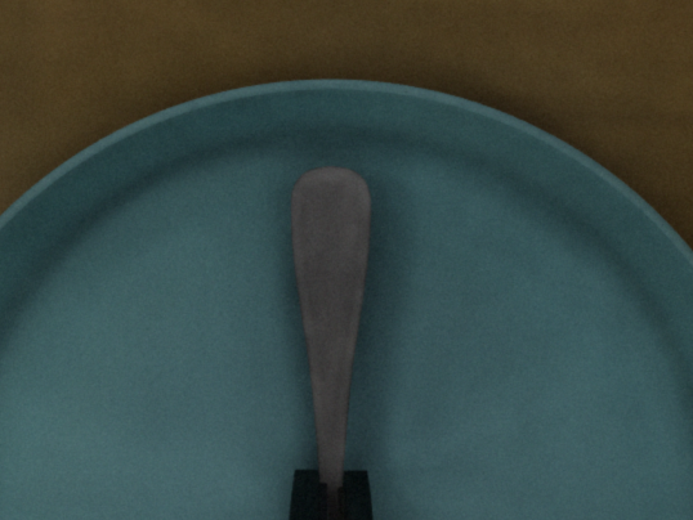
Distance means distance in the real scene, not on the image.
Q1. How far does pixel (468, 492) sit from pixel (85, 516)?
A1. That's roughly 9 centimeters.

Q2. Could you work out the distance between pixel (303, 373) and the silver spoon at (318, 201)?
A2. That's roughly 4 centimeters.

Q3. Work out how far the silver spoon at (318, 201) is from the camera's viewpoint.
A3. 14 centimeters.

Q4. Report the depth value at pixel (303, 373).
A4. Pixel (303, 373) sits about 16 centimeters away.

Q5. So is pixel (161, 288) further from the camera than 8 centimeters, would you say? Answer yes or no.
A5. Yes.

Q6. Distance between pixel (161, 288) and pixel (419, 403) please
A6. Around 6 centimeters, point to point.

